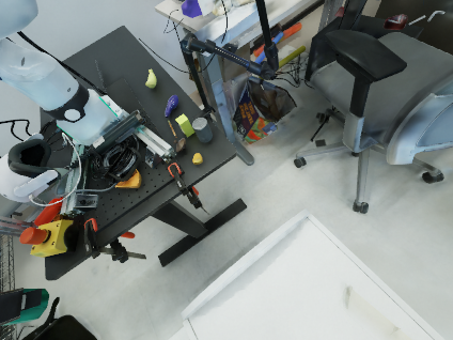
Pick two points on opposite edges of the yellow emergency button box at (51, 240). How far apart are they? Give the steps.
True span: about 8.6 cm
Edge pixels: (48, 223), (55, 256)
Span in the image = sqrt((55 - 48)^2 + (256 - 223)^2) = 34 px
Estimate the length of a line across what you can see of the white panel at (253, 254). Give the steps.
True span: about 24.0 cm
Edge pixels: (181, 315), (307, 209)
Span in the image = sqrt((307 - 181)^2 + (315 - 209)^2) = 165 px
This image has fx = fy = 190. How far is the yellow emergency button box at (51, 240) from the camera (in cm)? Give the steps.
Distance from the camera = focal length * true span / span in the image = 190 * 8.6 / 34 = 48.1 cm
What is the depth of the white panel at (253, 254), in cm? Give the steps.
Distance from the camera = focal length * true span / span in the image = 190 * 24.0 / 165 = 27.6 cm
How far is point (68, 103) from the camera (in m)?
0.481
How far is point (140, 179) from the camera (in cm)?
53.6
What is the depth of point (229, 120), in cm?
118.0
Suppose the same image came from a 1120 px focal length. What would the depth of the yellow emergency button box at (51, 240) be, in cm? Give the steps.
Distance from the camera = focal length * true span / span in the image = 1120 * 8.6 / 34 = 283.3 cm
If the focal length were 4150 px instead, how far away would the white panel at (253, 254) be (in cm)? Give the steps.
Distance from the camera = focal length * true span / span in the image = 4150 * 24.0 / 165 = 603.6 cm
